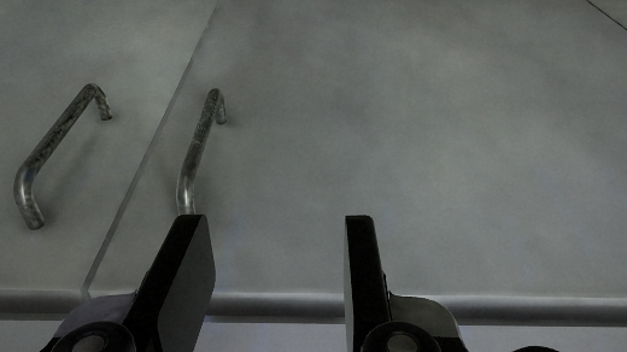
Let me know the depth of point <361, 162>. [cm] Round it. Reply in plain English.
Estimated at 28 cm.

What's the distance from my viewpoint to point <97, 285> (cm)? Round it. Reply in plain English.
21 cm, roughly.

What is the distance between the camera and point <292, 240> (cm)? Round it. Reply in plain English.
Close to 23 cm.

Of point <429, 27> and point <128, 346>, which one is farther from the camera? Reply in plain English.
Point <429, 27> is further.

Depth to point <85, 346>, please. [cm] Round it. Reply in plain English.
7 cm or so.

